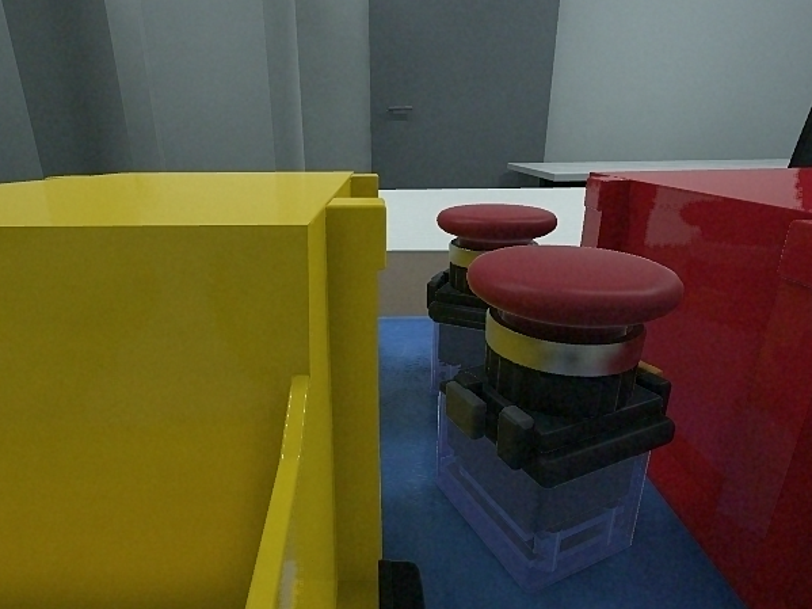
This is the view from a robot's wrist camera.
- depth to the red button at column 583, row 423 (inches): 3
- the red button at column 583, row 423 width, estimated (inches): 2
- true length of the red button at column 583, row 423 (inches): 3
